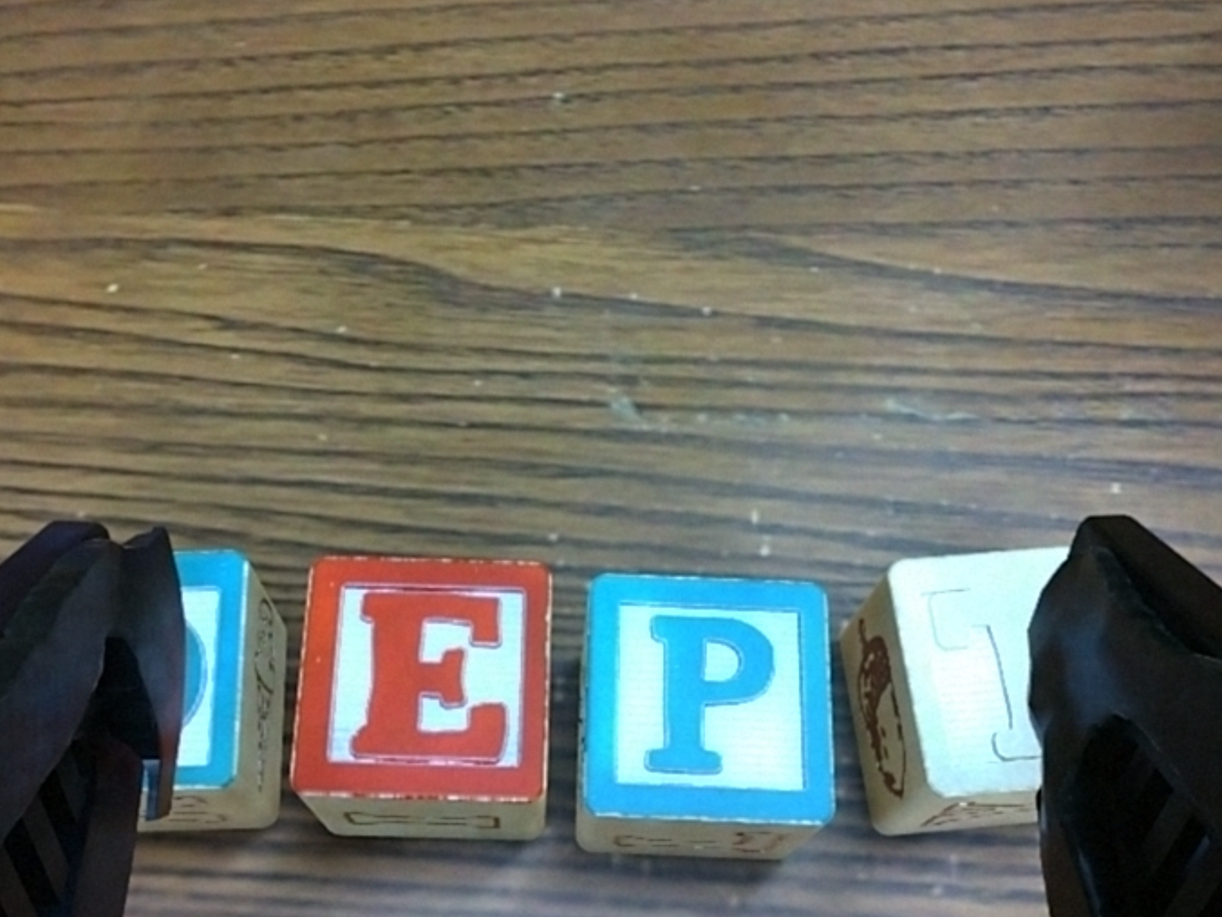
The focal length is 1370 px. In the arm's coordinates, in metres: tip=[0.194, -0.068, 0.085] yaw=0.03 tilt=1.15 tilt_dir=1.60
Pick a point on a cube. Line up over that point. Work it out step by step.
Cube: pixel (718, 706)
Where the gripper would land: (570, 815)
Offset right in the image: about 0.017 m
Offset up in the image: about 0.007 m
Image right, in the arm's axes = (cos(yaw), sin(yaw)) = (cos(0.03), sin(0.03)) = (1.000, 0.030)
Image up, in the arm's axes = (-sin(yaw), cos(yaw)) = (-0.030, 1.000)
Move = offset right * image right + offset up * image up = 0.017 * (1.000, 0.030) + 0.007 * (-0.030, 1.000) = (0.017, 0.008) m
Target = tip + move = (0.194, -0.068) + (0.017, 0.008) = (0.211, -0.060) m
Distance to move = sqrt(0.017^2 + 0.008^2) = 0.019 m
Already lined up (within 0.02 m)? 0.019 < 0.02, so yes
